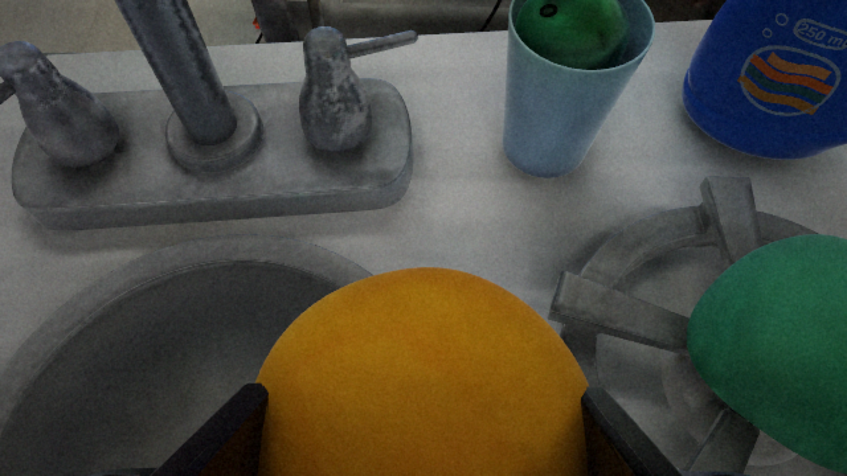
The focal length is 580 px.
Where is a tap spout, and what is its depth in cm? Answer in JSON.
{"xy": [164, 46], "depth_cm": 18.0}
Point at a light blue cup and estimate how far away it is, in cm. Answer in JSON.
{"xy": [572, 98], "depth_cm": 19.6}
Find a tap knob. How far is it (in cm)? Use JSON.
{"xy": [340, 122], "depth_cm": 21.2}
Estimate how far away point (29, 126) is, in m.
0.206
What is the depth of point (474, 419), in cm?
8.0
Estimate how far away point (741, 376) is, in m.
0.152
